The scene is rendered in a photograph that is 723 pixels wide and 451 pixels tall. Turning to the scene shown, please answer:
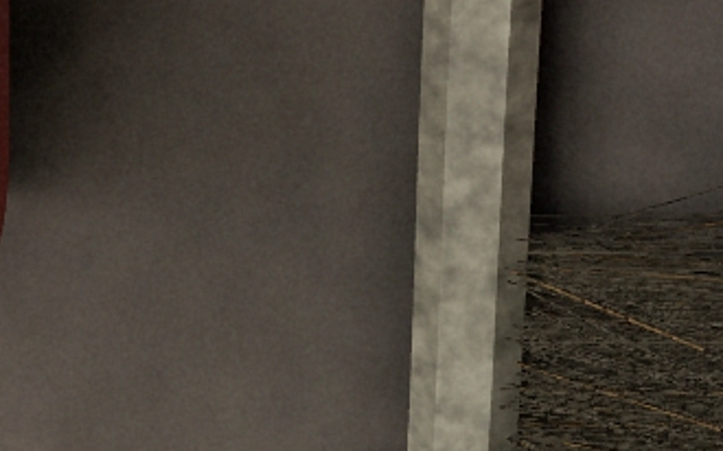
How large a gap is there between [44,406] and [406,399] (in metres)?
0.041

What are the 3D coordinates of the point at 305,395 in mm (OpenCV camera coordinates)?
(-6, 19, 192)

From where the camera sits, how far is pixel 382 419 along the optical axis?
192mm

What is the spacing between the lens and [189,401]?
0.637 feet

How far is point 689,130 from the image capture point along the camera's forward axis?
0.584 feet

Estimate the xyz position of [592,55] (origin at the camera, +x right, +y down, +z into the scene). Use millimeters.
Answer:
(25, -18, 177)

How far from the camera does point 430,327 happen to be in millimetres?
175

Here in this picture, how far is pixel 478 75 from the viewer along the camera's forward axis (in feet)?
0.543

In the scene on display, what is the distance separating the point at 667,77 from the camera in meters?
0.177

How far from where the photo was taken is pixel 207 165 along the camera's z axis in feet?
0.610

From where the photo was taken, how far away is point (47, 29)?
184mm

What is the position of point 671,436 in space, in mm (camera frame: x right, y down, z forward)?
(32, 22, 171)

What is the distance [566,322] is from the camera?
174mm
